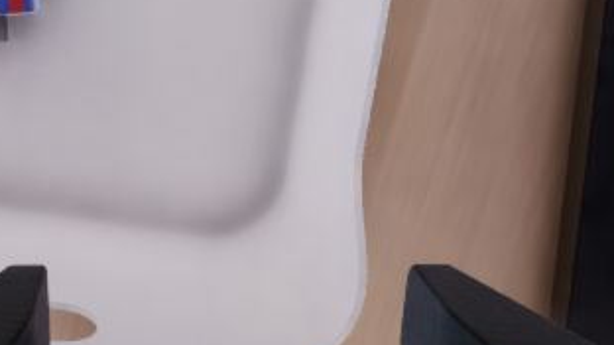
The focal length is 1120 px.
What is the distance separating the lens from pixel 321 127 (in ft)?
0.79

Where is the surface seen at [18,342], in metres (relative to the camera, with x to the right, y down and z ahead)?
(-0.023, 0.013, 0.086)

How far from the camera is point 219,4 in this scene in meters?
0.26

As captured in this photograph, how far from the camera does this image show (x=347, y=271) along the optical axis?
20.5 cm

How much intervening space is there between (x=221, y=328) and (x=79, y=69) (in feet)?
0.26

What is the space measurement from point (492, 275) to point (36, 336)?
202 mm

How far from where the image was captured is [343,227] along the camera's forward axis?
8.38 inches

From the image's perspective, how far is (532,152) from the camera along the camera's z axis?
279 mm

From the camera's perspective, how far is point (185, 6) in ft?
0.86

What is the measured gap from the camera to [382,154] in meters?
0.28

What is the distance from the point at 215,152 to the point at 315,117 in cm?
3.4

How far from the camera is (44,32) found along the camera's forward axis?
0.853ft

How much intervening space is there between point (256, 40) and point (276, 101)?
0.050 ft

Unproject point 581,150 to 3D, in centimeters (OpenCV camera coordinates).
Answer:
(6.2, -0.5, 26.9)

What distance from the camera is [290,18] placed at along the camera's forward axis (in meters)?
0.27

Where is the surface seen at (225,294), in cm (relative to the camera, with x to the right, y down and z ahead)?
(-1.7, 2.5, 23.3)
